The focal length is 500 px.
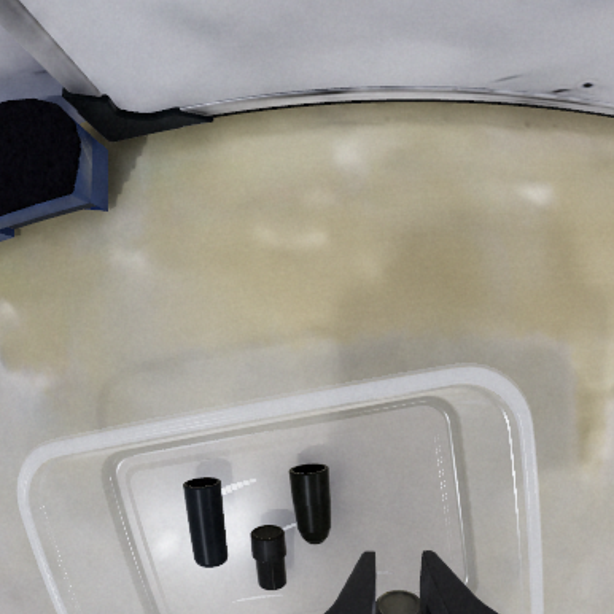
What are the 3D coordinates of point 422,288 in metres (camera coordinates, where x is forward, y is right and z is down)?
(0.186, 0.043, -0.008)

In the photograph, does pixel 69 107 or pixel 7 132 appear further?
pixel 69 107

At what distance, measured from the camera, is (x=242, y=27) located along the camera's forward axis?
0.454 feet

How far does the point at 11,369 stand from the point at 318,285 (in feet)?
0.453

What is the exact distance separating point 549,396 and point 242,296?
0.128 metres

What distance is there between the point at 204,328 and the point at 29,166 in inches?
3.58

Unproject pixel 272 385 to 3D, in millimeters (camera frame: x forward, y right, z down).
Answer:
(187, -13, 30)

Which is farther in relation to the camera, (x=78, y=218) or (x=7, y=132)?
(x=78, y=218)

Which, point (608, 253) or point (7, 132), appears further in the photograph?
point (608, 253)

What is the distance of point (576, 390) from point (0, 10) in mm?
236

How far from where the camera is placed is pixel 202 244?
0.629ft

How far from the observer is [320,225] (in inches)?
7.47

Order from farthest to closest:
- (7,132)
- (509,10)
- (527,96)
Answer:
(527,96) → (7,132) → (509,10)

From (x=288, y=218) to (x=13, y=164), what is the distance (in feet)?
0.345

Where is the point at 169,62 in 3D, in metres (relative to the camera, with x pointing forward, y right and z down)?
(0.151, -0.047, -0.083)

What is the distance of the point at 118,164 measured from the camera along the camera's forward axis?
0.643 feet

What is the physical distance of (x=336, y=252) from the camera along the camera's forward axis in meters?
0.189

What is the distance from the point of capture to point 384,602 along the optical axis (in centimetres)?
10.9

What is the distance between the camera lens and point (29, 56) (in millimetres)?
144

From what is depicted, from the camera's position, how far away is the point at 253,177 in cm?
19.2

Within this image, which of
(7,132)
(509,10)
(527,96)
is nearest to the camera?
(509,10)

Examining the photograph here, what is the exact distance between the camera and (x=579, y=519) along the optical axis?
0.580ft

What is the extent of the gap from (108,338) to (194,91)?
0.100 m
